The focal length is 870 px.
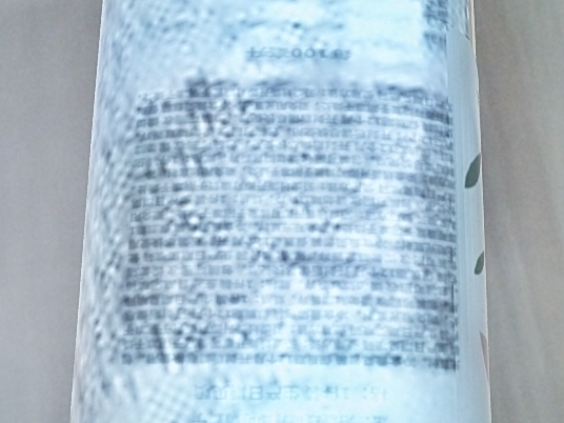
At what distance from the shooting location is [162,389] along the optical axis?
11.3 cm

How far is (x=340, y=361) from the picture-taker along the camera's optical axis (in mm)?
112

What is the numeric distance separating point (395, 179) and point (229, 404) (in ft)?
0.12

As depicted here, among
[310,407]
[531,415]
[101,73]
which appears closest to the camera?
[310,407]

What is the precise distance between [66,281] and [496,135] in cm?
9.6

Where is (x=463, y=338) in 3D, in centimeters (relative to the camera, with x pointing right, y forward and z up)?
(2.5, 11.8, -1.7)

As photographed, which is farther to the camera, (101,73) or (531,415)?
(531,415)

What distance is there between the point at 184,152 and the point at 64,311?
0.236 ft

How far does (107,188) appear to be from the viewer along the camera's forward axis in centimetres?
12.5

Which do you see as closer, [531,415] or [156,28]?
[156,28]

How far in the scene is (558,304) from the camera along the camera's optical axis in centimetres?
17.6

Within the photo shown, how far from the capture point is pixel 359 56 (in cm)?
12.4

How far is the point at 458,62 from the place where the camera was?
130mm

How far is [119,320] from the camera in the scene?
0.12 metres

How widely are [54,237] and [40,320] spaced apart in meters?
0.02

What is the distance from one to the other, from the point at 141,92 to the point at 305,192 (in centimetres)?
2.8

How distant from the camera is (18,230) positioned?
184mm

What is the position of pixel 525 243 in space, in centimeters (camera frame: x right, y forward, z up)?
(5.1, 18.0, -0.7)

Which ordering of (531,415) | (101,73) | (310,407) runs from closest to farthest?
(310,407), (101,73), (531,415)

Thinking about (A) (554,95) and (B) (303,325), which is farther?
(A) (554,95)

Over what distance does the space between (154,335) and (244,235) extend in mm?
18

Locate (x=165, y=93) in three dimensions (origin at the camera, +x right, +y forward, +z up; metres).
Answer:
(-0.016, 0.124, 0.017)

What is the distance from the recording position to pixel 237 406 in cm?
11.1
